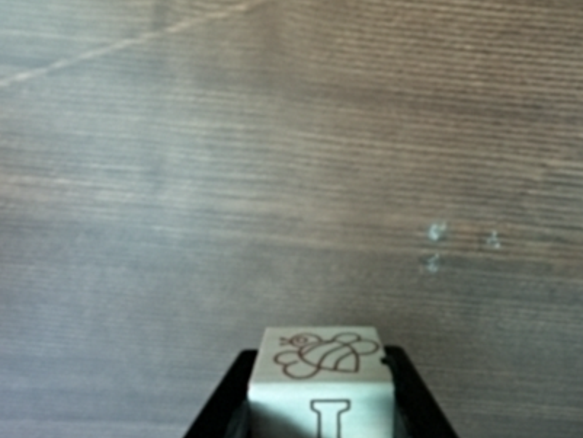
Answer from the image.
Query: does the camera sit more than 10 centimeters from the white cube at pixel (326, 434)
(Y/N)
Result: N
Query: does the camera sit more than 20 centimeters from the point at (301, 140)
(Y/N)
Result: N
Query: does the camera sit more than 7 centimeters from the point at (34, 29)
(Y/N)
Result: Y
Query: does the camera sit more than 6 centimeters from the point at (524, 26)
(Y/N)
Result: Y
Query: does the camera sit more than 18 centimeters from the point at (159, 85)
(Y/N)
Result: N
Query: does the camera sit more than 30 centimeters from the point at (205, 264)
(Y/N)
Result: N
